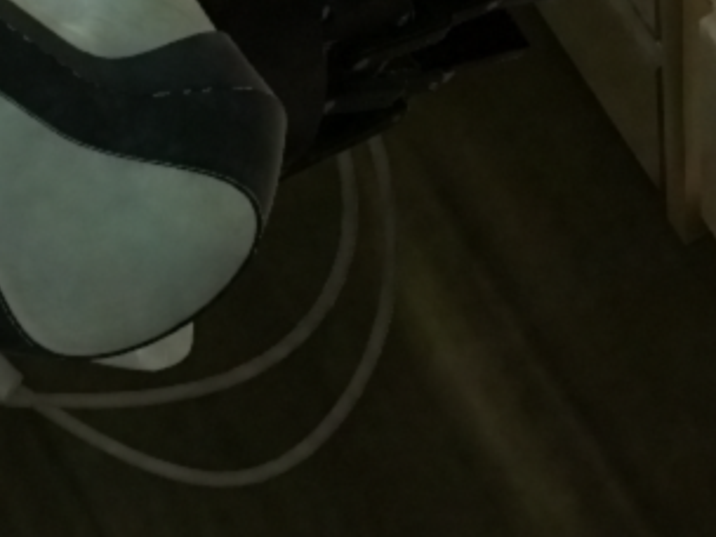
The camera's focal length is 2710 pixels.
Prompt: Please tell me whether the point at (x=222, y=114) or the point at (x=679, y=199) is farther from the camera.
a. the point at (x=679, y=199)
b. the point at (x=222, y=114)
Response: a

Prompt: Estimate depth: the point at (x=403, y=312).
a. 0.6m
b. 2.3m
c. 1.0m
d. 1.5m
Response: d

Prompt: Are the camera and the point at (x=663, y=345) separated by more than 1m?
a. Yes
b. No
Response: a

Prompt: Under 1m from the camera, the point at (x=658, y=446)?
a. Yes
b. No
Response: b

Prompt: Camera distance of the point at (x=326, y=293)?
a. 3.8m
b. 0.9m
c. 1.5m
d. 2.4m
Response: c

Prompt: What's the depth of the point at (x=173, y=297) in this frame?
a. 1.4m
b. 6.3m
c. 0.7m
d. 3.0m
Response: c

